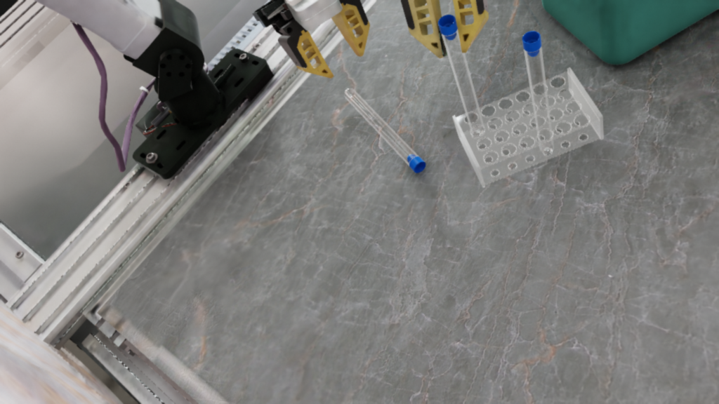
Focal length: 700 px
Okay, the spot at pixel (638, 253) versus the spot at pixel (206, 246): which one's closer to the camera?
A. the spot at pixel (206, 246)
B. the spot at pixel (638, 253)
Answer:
B.
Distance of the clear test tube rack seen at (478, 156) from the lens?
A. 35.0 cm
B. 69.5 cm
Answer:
B.
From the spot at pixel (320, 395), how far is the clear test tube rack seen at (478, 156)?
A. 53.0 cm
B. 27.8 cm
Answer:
B.
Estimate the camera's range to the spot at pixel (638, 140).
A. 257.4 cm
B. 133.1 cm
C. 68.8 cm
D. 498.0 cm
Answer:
C.
